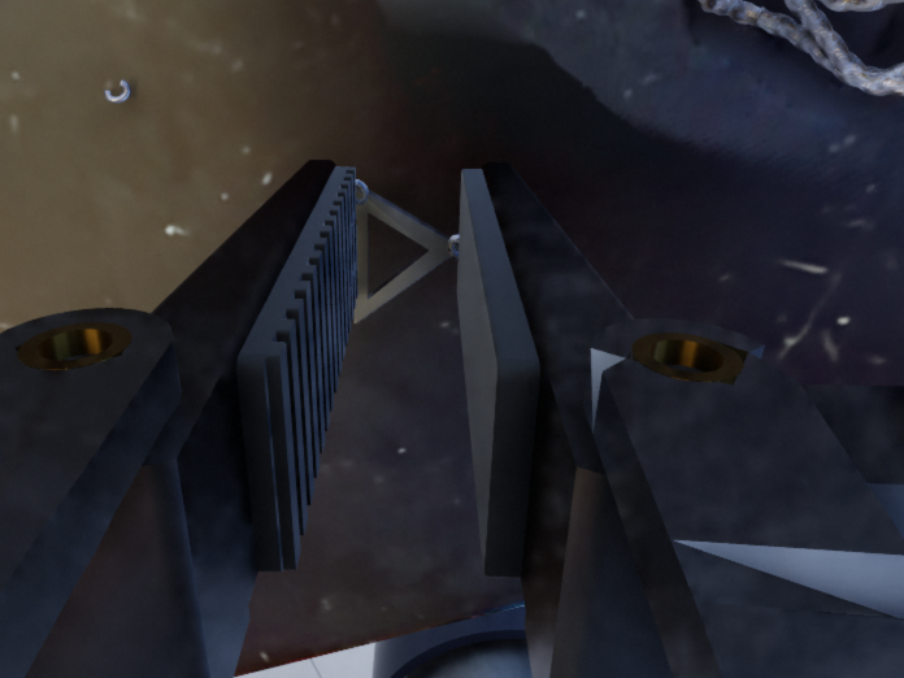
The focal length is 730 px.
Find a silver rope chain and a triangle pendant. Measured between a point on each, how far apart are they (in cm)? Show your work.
Silver rope chain: at (844, 69), depth: about 11.2 cm
Triangle pendant: at (438, 244), depth: about 11.2 cm
Offset in the image plane: about 6.8 cm
Depth offset = 11.2 - 11.2 = 0.0 cm
Total distance = sqrt(offset in the image plane^2 + depth offset^2) = sqrt(6.8^2 + 0.0^2) = 6.8 cm
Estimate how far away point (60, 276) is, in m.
0.138
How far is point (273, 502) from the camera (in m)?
0.057
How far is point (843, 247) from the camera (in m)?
0.133
